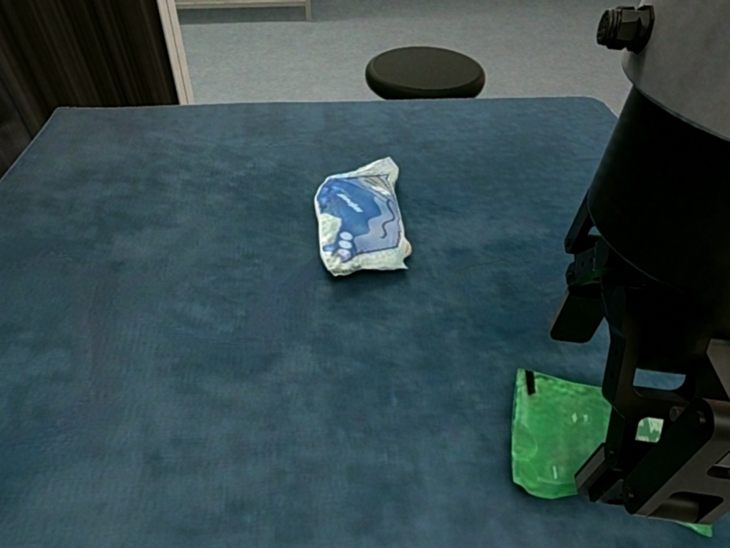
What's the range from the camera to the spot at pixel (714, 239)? 12.3cm
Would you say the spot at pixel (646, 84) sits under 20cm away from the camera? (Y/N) Y
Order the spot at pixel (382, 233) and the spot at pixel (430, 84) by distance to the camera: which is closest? The spot at pixel (382, 233)
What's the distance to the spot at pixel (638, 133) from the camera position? 13.2cm
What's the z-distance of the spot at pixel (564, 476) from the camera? 22.7cm
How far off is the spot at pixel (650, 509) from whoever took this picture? 15.4cm
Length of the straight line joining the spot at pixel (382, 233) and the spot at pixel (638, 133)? 22.6cm
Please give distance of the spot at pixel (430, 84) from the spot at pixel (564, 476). 114.6cm
